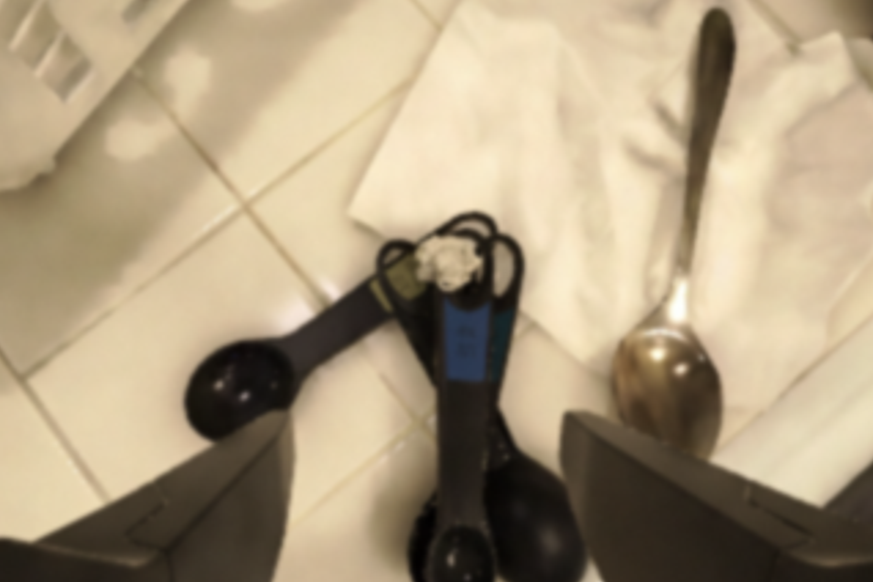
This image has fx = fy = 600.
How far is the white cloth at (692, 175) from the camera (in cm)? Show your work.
Real size ≈ 18.1 cm
Edges: (434, 46), (867, 263)
Size in pixels = √((867 − 434)² + (263 − 46)²) = 484 px
Distance from the camera = focal length × real size ÷ size in pixels = 600 × 18.1 ÷ 484 = 22.4 cm
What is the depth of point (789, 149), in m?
0.241
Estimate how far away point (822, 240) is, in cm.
22.6
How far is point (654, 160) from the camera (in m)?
0.239
